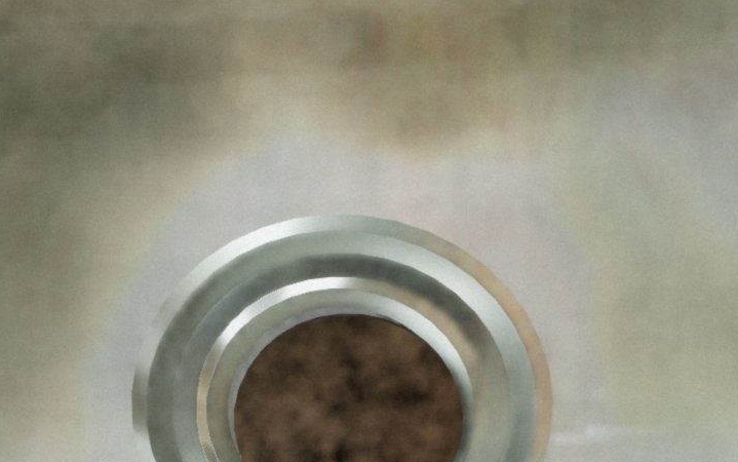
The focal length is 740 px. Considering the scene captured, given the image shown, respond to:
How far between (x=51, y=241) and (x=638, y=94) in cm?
15.4

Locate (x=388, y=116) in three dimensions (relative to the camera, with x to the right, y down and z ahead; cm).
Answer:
(0.5, -2.9, 18.6)

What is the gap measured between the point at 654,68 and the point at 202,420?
14.7cm

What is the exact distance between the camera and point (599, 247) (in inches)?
7.55

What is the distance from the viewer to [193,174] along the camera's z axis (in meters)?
0.188

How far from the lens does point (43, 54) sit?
0.183 meters

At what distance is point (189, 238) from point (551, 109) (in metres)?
0.098

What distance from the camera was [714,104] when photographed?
186 millimetres

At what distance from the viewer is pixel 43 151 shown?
18.7cm

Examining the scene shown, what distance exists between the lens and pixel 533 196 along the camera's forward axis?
190mm

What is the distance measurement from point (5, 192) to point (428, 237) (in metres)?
0.108

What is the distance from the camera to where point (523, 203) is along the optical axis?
0.190m

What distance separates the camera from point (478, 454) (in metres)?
0.198

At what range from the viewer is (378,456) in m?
0.194

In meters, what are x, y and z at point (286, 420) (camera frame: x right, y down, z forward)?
(-0.021, 0.049, 0.193)

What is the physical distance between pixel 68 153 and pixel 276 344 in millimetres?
71

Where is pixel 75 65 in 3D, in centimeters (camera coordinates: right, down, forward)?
(-7.3, -4.1, 18.3)

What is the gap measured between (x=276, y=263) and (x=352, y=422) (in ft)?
0.151
